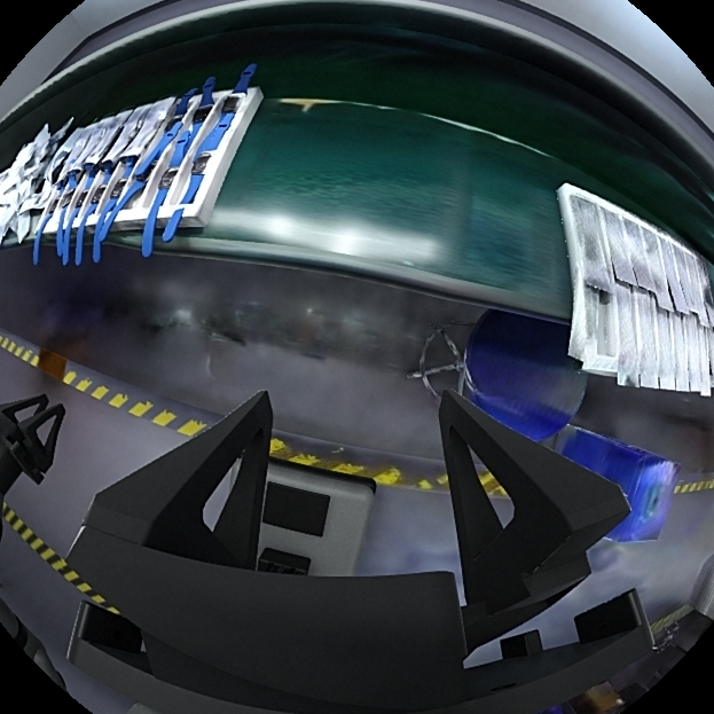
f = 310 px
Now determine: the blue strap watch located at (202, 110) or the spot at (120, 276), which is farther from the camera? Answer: The spot at (120, 276)
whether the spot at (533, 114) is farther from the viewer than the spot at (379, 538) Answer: No
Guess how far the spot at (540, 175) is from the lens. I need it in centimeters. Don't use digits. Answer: Thirty-nine centimetres
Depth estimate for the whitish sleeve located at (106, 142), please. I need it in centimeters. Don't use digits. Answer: Thirty-six centimetres
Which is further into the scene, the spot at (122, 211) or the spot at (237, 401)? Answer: The spot at (237, 401)
